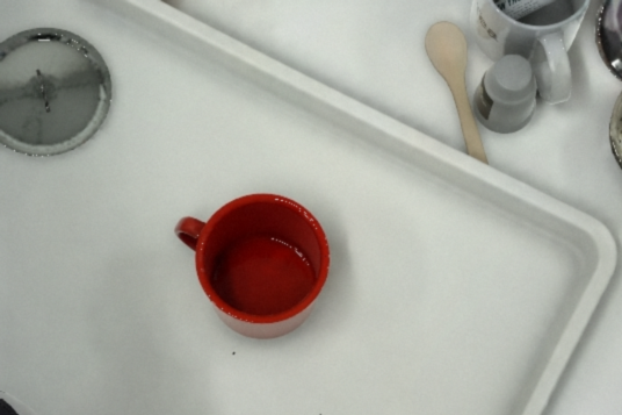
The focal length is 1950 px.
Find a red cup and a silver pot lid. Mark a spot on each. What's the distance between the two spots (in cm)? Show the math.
Red cup: pixel (266, 238), depth: about 141.6 cm
Silver pot lid: pixel (36, 85), depth: about 143.8 cm
Difference in the image plane: about 20.5 cm
Depth difference = 143.8 - 141.6 = 2.2 cm
Distance = sqrt(difference in the image plane^2 + depth difference^2) = sqrt(20.5^2 + 2.2^2) = 20.6 cm
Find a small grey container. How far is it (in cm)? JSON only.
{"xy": [515, 101], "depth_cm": 140.2}
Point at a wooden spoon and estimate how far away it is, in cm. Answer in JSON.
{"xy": [446, 57], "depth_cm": 146.2}
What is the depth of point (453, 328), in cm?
140.7
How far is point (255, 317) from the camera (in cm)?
131.9
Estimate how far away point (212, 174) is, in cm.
143.0
